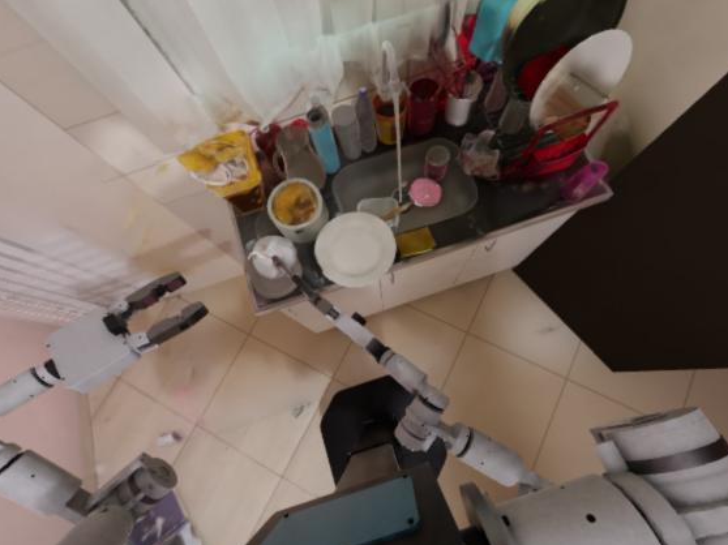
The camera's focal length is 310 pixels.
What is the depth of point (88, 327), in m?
0.674
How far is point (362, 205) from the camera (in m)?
1.057
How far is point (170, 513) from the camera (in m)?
1.607
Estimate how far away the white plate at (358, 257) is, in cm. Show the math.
Physical size: about 24.9 cm
Opposite edges: (319, 265), (392, 233)
Size in the image = sqrt((392 - 319)^2 + (265 - 233)^2) = 80 px
Depth = focal length * physical size / size in the image = 310 * 24.9 / 80 = 96.5 cm
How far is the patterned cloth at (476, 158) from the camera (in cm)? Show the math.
Physical size: about 13.6 cm
Opposite edges: (475, 174), (480, 133)
Size in the image = sqrt((480 - 475)^2 + (174 - 133)^2) = 41 px
Depth = focal length * physical size / size in the image = 310 * 13.6 / 41 = 102.8 cm
